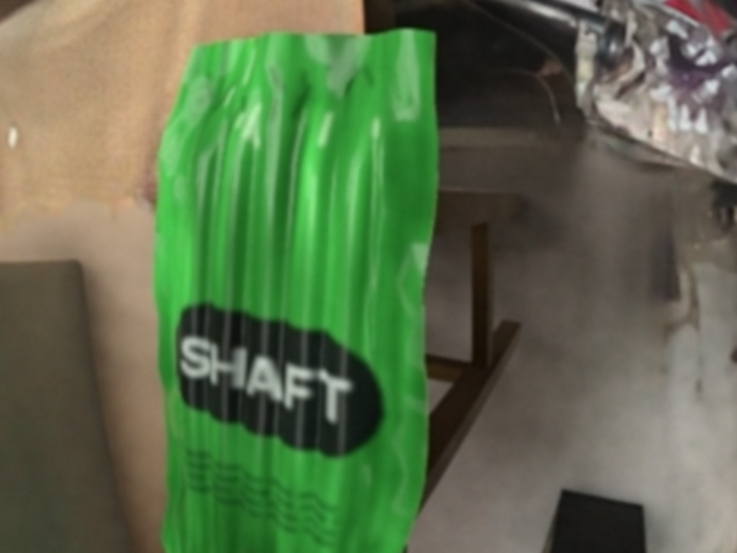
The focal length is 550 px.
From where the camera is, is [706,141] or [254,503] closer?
[254,503]

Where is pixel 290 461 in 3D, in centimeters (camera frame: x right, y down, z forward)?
(-1.5, 3.6, 10.2)

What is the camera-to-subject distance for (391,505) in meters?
0.100

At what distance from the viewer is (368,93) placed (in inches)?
3.55

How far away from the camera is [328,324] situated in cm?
9.6

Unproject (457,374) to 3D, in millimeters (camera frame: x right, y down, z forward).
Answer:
(99, 109, 601)

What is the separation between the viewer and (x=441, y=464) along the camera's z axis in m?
0.400

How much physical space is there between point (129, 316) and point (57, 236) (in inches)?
1.37

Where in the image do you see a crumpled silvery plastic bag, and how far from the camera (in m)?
[680,77], 0.527 m

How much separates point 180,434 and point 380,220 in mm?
69

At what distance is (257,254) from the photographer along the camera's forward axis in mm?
99

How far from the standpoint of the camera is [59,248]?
0.135 metres

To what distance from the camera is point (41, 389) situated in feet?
0.382

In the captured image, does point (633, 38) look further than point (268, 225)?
Yes

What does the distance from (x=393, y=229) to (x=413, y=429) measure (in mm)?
36

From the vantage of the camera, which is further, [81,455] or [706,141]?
[706,141]

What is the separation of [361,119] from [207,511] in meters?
0.092

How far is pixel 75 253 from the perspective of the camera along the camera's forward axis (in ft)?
0.433
